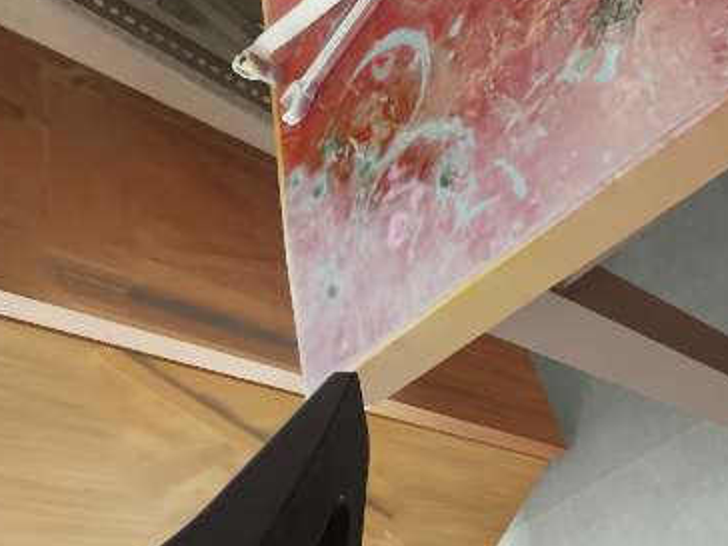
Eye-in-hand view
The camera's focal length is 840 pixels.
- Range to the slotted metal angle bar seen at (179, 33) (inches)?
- 51.3 inches.
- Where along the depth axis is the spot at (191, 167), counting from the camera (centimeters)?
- 117.0 centimeters.
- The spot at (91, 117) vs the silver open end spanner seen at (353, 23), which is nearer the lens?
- The silver open end spanner seen at (353, 23).
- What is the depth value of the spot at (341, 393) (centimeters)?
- 9.5 centimeters.
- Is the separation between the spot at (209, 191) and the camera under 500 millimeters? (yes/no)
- No.
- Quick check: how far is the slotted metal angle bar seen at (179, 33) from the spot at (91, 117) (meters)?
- 0.257 meters.
